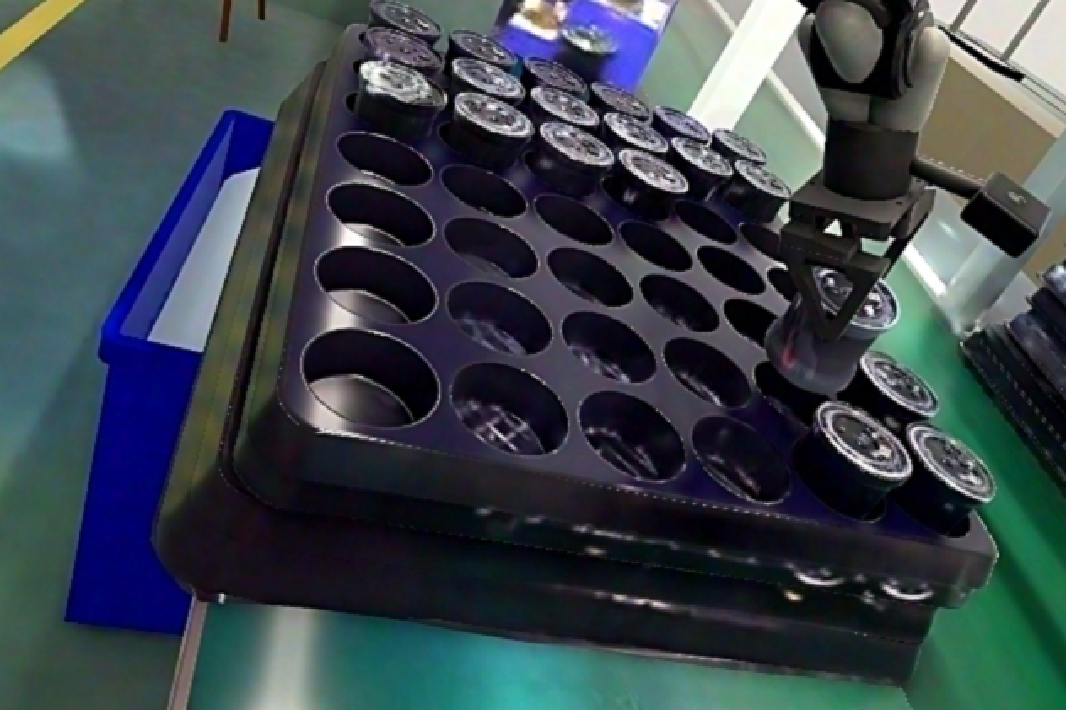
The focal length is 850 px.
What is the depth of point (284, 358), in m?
0.434
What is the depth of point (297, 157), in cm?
69.6
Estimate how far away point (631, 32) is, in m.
1.290
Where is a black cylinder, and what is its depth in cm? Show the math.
Position in the image: (859, 461)
Endpoints: (813, 423), (885, 495)
Size in pixels = √((885 − 813)² + (495 − 423)²) = 102 px
Physical size ≈ 6.5 cm
Distance from the camera = focal length × physical size ÷ size in pixels = 850 × 6.5 ÷ 102 = 54.2 cm
